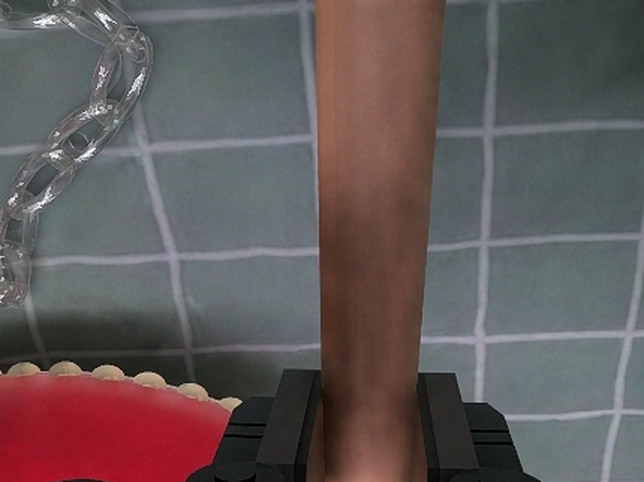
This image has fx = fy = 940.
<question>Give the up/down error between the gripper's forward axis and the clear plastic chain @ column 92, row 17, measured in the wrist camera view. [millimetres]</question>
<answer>up: 66 mm</answer>
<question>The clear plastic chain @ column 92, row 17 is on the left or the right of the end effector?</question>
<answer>left</answer>
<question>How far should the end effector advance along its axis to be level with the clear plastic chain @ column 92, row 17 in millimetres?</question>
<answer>about 98 mm</answer>
